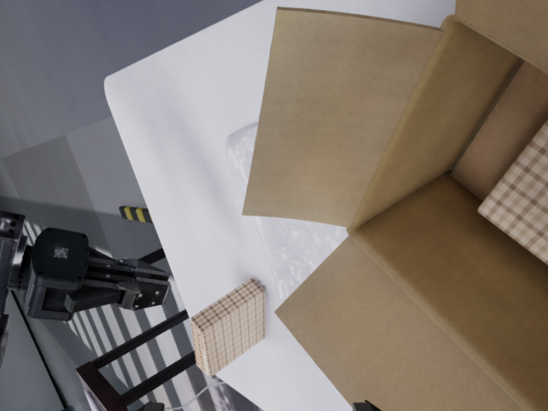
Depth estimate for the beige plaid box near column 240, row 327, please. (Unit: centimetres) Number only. 64.5
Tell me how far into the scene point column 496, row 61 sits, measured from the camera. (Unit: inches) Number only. 10.2
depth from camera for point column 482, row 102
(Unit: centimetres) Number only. 28.9
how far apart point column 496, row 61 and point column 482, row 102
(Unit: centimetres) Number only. 3.4
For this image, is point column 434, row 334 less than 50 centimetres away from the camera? yes
